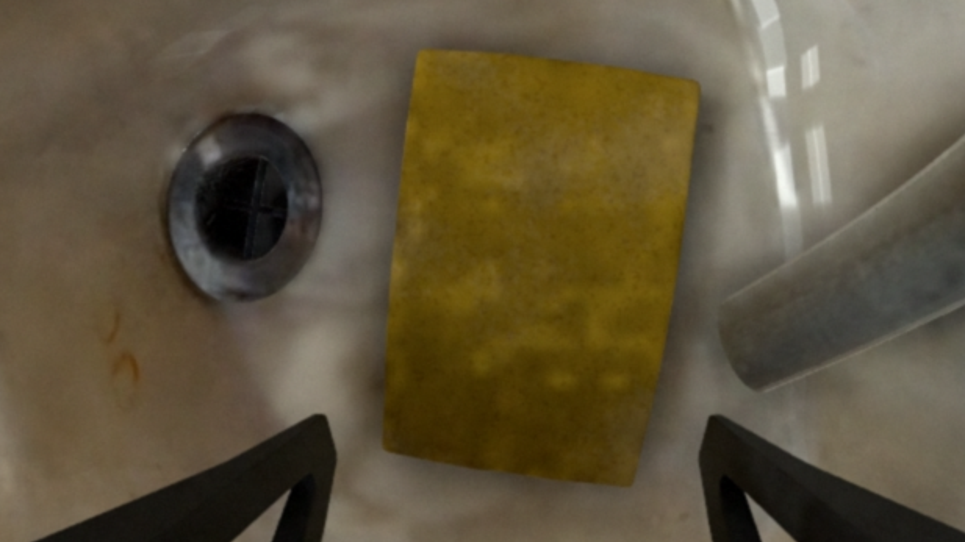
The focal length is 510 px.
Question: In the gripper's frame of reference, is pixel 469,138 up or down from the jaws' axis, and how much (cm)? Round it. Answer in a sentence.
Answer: The up/down move of the end effector in its own frame that lines it up with pixel 469,138 is 6 centimetres up.

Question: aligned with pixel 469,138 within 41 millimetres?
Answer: no

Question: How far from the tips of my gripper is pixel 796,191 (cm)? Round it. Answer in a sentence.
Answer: The separation between the fingertips and pixel 796,191 measures 10 centimetres.

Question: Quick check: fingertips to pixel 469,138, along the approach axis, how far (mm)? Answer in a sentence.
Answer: The gripper's remaining advance to be level with pixel 469,138 is 37 millimetres.

